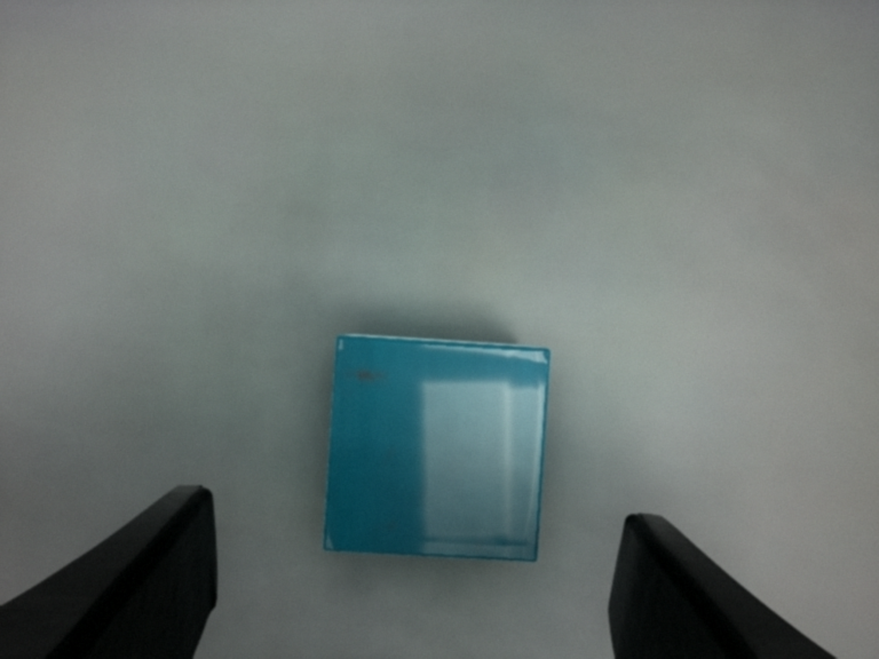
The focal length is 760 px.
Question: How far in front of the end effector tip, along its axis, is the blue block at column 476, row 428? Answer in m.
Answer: 0.020 m

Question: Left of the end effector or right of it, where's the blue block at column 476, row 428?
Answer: Right

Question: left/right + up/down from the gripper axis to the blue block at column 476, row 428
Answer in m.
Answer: Right by 0.010 m; up by 0.011 m

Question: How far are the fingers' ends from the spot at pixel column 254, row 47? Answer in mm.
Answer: 120 mm

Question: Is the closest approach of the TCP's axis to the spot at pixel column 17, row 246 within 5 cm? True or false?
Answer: False

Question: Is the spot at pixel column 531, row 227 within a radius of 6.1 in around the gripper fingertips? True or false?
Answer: True

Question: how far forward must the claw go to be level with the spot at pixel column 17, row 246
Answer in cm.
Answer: 6.7 cm

